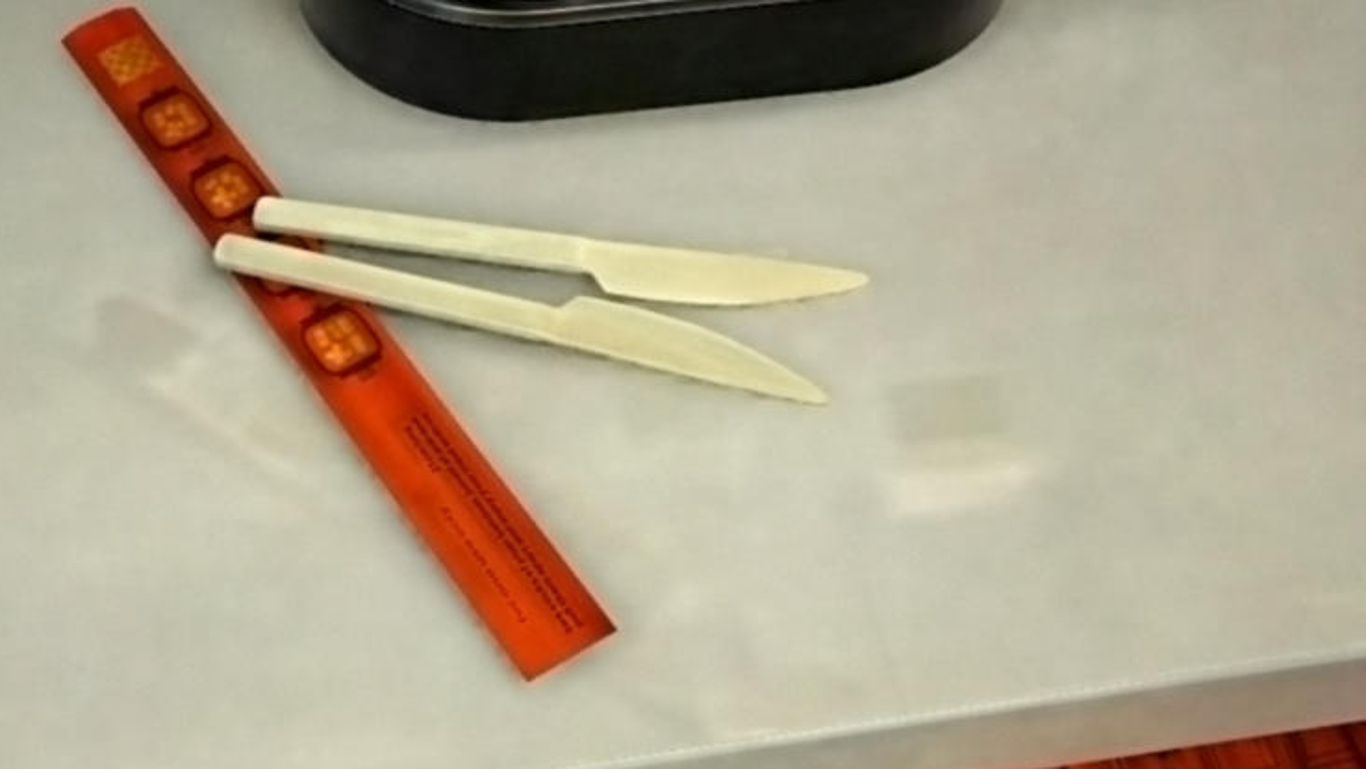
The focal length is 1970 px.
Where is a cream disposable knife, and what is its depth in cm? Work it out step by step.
Position in the image: (586, 314)
Endpoints: (220, 238), (798, 374)
Apparent span = sqrt((798 - 220)**2 + (374 - 238)**2) = 594 px
Actual span ~ 14.2 cm
Distance = focal length * actual span / apparent span = 1970 * 14.2 / 594 = 47.1 cm
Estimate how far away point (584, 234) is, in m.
0.49
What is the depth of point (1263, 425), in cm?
45.8
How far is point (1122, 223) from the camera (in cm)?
49.0
